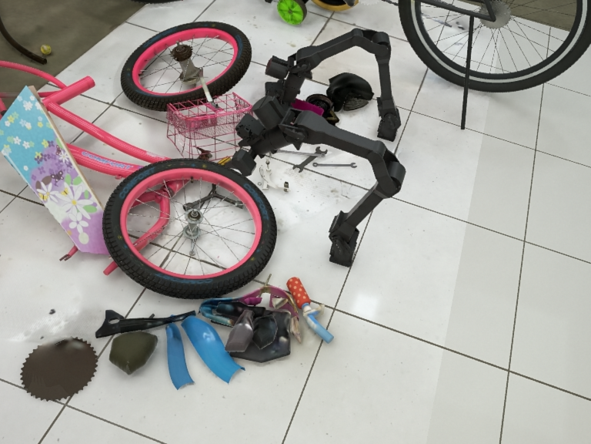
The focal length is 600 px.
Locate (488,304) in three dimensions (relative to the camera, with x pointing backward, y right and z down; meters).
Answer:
(-1.710, 0.558, 0.238)

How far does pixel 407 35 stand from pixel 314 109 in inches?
20.86

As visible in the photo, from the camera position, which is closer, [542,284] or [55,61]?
[542,284]

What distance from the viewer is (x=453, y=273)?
1.775 m

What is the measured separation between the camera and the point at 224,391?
1.455 m

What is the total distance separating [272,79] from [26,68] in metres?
0.856

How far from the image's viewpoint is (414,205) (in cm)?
195.1

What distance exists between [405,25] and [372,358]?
136.4 cm

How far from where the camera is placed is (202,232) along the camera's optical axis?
1782 millimetres

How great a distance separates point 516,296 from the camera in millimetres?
1740

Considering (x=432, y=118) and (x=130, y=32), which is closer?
(x=432, y=118)

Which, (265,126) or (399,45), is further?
(399,45)

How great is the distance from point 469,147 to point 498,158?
0.370ft

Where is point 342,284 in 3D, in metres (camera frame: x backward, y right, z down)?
(-1.706, 0.133, 0.177)

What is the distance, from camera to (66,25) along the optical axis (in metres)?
2.422

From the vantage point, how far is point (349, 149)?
1.454 metres

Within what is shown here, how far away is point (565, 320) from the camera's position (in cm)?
169.9
